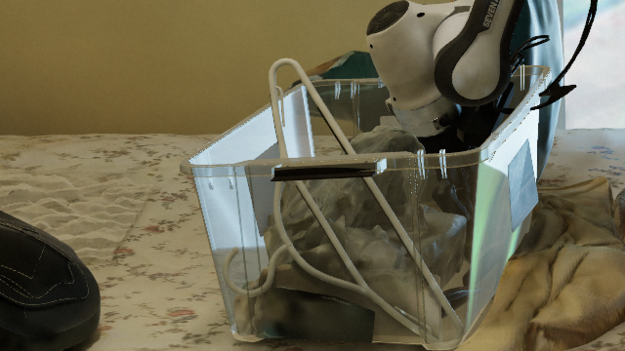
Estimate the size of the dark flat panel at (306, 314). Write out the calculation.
Actual size ≈ 14.4 cm
Edges: (262, 312), (374, 317)
Size in the image = √((374 − 262)² + (317 − 312)²) = 112 px
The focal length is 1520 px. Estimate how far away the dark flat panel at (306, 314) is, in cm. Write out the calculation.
Distance from the camera = focal length × actual size / size in the image = 1520 × 14.4 / 112 = 195.4 cm
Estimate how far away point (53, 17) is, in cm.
332.9
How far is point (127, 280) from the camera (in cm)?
223.2
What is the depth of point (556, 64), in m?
2.495
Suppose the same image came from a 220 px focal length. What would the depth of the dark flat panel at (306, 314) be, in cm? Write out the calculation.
Distance from the camera = focal length × actual size / size in the image = 220 × 14.4 / 112 = 28.3 cm
